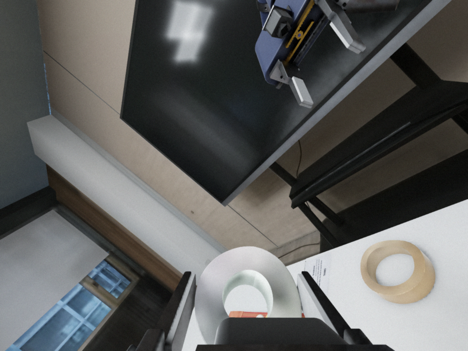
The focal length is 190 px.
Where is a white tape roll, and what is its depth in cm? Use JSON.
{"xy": [215, 277], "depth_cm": 12.7}
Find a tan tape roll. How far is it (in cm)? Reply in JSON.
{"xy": [426, 273], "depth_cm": 27.1}
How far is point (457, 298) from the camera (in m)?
0.244
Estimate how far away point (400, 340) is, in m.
0.260
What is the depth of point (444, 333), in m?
0.232
